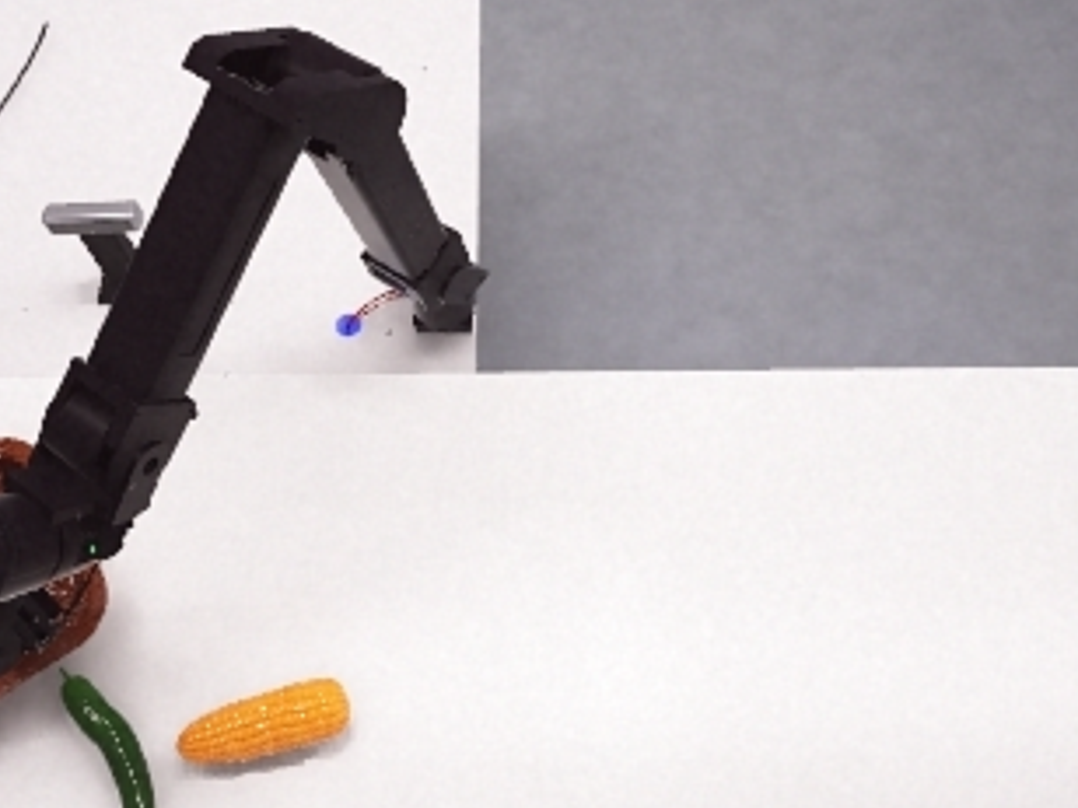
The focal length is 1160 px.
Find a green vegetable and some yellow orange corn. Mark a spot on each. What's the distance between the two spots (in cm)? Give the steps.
Green vegetable: pixel (113, 736), depth ~ 89.2 cm
Yellow orange corn: pixel (239, 736), depth ~ 86.4 cm
Difference across the image ~ 10.1 cm
Depth difference = 89.2 - 86.4 = 2.8 cm
Distance = sqrt(difference across the image**2 + depth difference**2) = sqrt(10.1**2 + 2.8**2) = 10.5 cm
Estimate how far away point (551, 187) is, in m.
2.031
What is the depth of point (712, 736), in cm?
85.9
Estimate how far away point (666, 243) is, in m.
1.946
